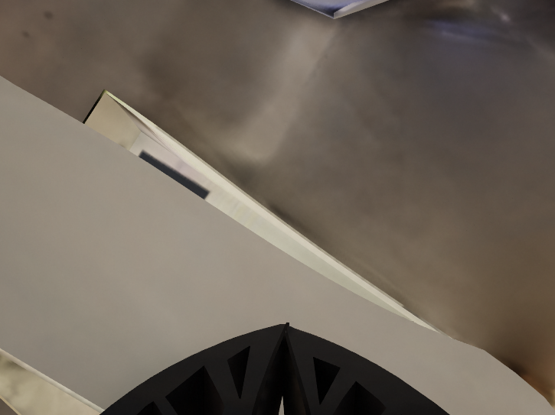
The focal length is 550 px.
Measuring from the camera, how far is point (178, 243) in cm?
16.3

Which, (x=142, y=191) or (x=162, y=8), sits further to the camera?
(x=162, y=8)

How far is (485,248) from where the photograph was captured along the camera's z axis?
0.281m

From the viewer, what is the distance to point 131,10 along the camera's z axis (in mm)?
278

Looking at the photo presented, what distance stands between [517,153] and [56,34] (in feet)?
0.788

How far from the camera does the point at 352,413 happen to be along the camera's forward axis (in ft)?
0.279

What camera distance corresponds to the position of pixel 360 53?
0.278 meters

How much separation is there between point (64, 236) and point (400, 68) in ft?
0.655

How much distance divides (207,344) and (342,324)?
0.233ft

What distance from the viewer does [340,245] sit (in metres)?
0.282

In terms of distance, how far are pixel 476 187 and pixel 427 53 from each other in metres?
0.072

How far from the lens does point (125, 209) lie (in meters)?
0.162

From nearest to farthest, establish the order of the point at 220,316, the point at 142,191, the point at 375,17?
the point at 220,316, the point at 142,191, the point at 375,17

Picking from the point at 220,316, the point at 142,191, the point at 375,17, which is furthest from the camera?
the point at 375,17

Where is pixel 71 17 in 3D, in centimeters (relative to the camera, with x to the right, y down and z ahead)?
(-10.4, -9.6, 27.9)

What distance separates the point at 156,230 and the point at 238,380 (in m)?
0.076

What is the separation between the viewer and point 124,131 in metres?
0.254

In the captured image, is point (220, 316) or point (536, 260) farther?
point (536, 260)

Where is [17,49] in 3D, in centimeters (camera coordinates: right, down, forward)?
(-13.2, -8.0, 28.0)

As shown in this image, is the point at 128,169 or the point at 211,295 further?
the point at 128,169

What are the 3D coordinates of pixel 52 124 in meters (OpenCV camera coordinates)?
(-0.074, -0.027, 0.182)

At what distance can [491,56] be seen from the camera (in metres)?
0.277

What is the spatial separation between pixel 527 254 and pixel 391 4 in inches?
5.65
